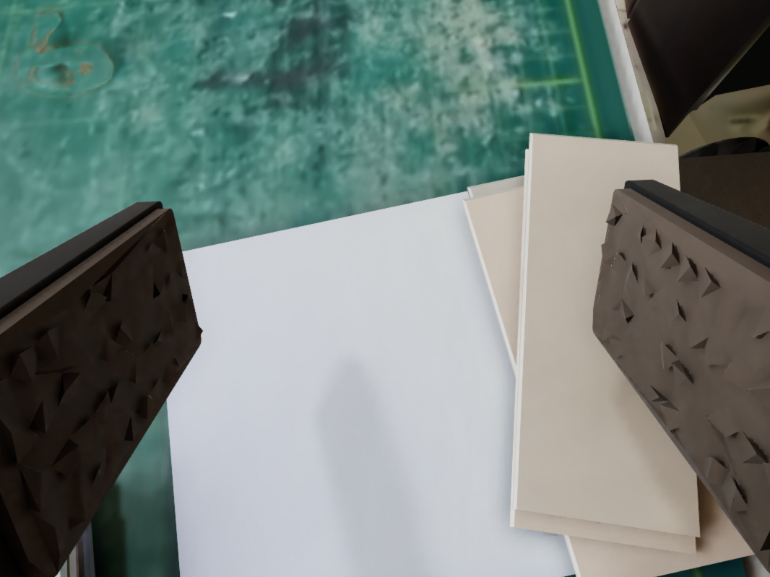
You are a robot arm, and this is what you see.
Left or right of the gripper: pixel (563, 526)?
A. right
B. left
A. right
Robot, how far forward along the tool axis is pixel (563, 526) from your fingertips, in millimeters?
6 millimeters
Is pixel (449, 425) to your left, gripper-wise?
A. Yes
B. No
B. No
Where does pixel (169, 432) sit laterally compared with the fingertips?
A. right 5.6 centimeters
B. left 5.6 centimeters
B. left 5.6 centimeters
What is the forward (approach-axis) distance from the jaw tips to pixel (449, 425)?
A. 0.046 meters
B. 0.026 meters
B. 0.026 meters
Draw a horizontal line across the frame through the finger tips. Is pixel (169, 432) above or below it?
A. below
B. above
A. below
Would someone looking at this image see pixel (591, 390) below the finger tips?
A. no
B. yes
B. yes
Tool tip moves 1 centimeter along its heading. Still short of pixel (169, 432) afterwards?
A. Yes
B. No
A. Yes
